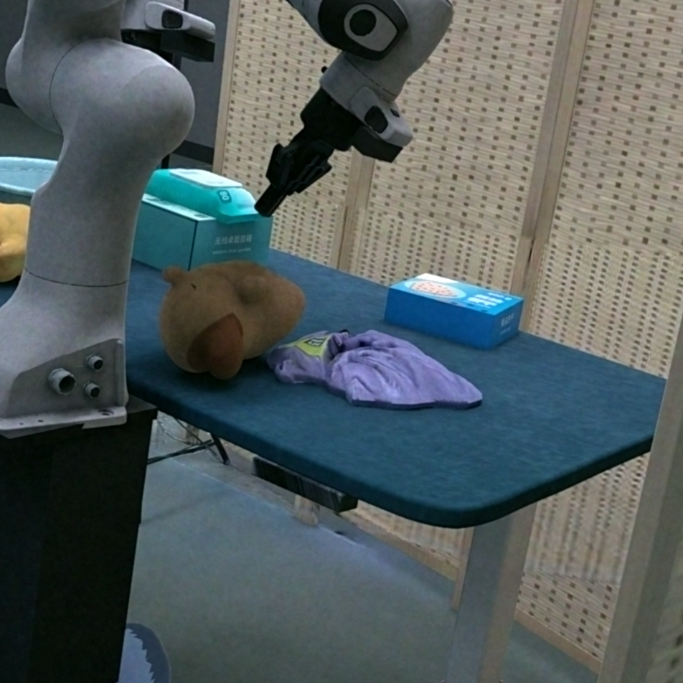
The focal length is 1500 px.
Question: I'd like the distance from the camera to the teal wipes pack at (223, 202).
a: 5 feet
b: 7 feet
Answer: b

Question: I'd like the distance from the camera to the purple cloth at (399, 371).
a: 6 feet
b: 3 feet
Answer: a

Question: I'd like the distance from the camera to the brown plush toy at (239, 303).
a: 12 feet
b: 8 feet
c: 17 feet
d: 6 feet
Answer: d

